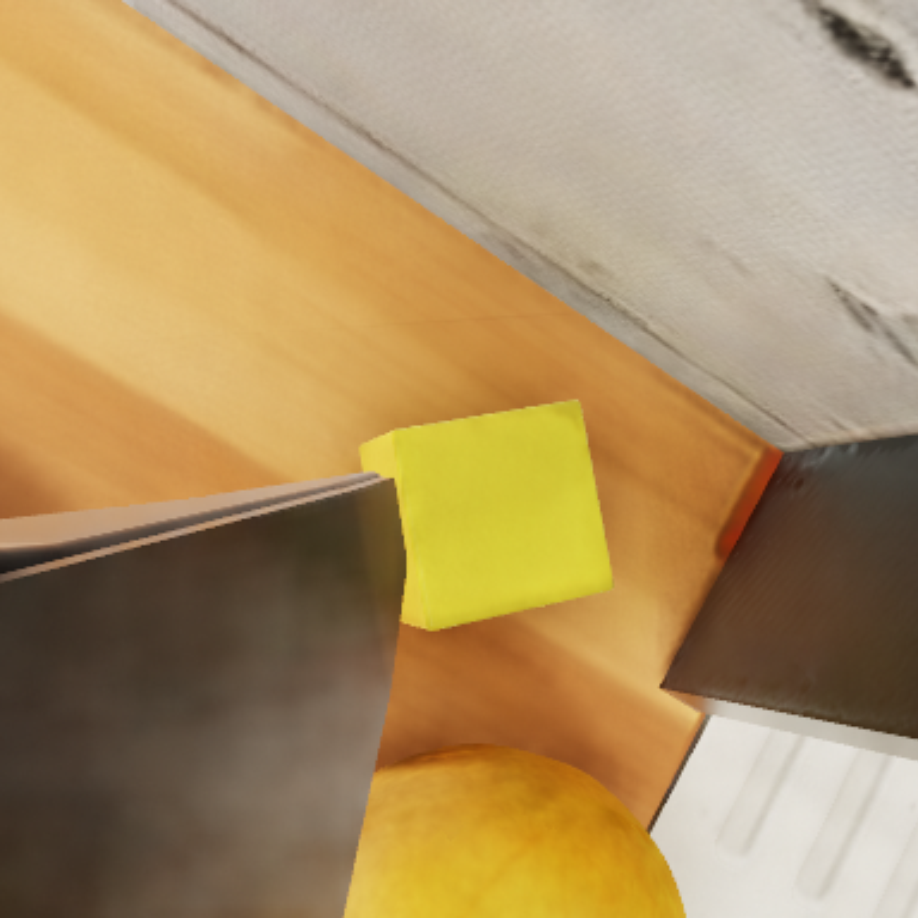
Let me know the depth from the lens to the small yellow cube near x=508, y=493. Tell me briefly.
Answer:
Roughly 182 mm.
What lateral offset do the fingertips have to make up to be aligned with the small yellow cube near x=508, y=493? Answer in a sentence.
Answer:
My estimate is 20 mm to the left.
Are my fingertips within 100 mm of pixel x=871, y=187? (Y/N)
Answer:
Y
